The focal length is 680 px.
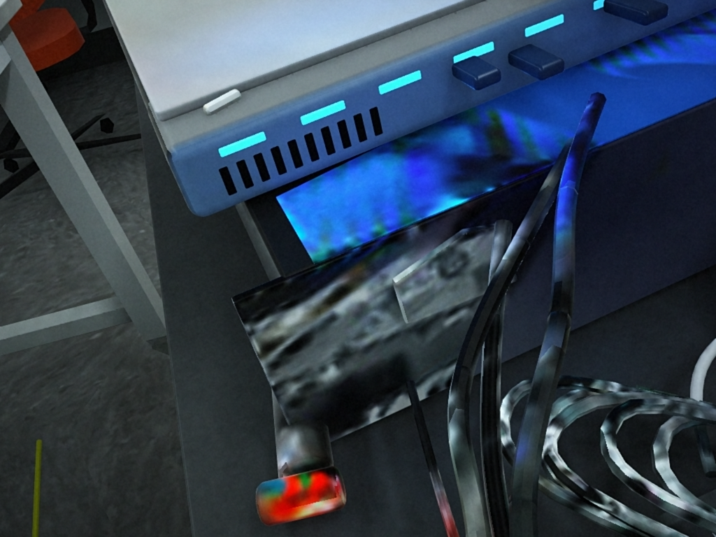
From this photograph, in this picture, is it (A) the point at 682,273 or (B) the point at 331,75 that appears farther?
(A) the point at 682,273

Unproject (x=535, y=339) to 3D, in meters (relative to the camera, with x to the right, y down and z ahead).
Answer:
(0.077, 0.031, 0.291)

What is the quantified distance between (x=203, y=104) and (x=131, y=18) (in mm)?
138

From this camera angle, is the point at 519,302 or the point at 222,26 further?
the point at 222,26

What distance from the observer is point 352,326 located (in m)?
0.25

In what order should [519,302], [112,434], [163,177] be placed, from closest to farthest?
1. [519,302]
2. [163,177]
3. [112,434]

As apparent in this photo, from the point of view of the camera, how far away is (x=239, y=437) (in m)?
0.30

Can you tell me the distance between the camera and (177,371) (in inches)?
13.25

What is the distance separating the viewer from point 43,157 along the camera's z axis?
111.2cm

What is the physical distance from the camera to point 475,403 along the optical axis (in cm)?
28.3

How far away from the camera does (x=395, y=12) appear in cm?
28.8

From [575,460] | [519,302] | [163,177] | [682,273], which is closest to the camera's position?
[575,460]

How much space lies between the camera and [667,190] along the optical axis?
27.0cm

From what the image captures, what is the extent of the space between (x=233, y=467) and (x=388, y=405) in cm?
7.1

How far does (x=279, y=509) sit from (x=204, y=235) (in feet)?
0.73

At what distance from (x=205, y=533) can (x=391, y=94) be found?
7.33 inches

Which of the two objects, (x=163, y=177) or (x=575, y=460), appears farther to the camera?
(x=163, y=177)

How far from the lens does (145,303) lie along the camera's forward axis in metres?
1.32

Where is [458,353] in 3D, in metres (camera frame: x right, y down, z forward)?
(0.041, 0.035, 0.278)

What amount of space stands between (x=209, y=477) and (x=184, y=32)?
208mm

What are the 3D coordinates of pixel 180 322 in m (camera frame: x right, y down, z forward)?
(-0.096, 0.029, 0.366)

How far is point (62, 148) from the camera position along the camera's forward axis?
1.11 meters

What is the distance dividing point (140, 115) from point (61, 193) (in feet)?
2.09
